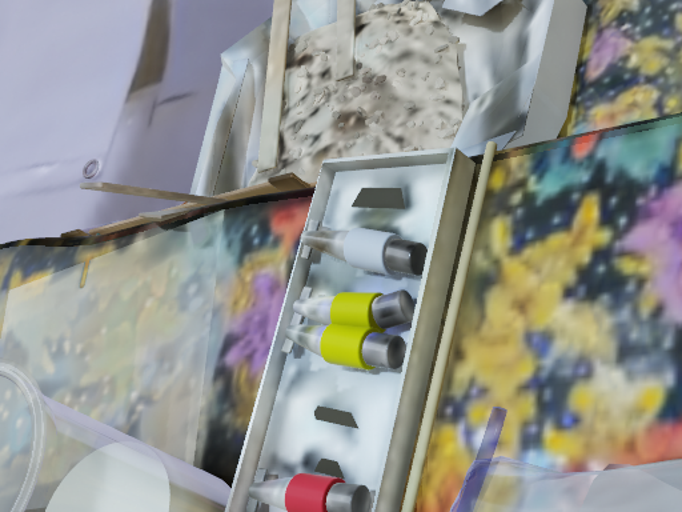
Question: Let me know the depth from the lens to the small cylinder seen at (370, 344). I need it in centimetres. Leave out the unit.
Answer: 30.6

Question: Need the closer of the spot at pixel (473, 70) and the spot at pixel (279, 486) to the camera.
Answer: spot at pixel (279, 486)

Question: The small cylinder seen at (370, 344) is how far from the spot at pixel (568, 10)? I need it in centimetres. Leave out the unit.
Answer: 21.9

